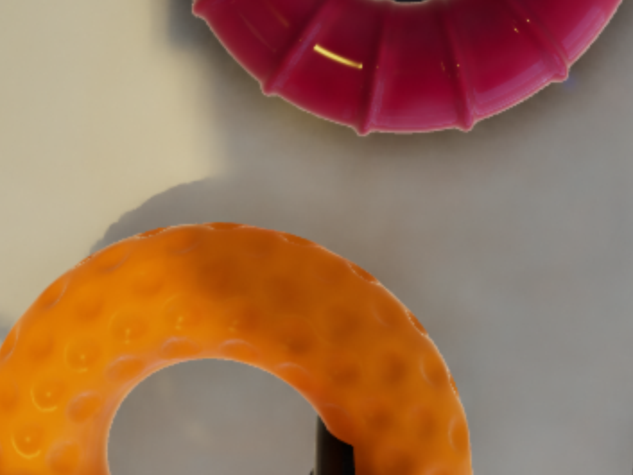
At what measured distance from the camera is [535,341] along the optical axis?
0.669 ft

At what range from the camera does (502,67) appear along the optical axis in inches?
6.69

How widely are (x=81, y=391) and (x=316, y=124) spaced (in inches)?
3.16

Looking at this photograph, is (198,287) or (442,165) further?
(442,165)

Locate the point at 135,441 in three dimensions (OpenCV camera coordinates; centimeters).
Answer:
(-4.3, 4.9, 21.0)

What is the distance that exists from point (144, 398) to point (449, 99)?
0.100m

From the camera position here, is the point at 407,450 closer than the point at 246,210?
Yes

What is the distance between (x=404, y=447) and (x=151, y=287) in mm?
48

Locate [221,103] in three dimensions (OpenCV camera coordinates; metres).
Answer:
(-0.021, -0.030, 0.194)

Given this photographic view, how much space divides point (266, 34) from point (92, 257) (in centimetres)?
5.5

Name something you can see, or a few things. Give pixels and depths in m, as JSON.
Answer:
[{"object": "orange ring", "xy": [368, 386], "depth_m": 0.140}, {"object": "magenta toy", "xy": [311, 31], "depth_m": 0.167}]

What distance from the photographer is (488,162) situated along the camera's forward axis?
7.69 inches

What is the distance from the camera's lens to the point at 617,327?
0.203 meters

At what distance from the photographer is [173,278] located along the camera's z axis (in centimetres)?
14.0

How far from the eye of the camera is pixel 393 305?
147 mm

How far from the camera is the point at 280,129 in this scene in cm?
19.5

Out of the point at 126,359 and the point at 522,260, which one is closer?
the point at 126,359

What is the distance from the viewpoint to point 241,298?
13.9 centimetres
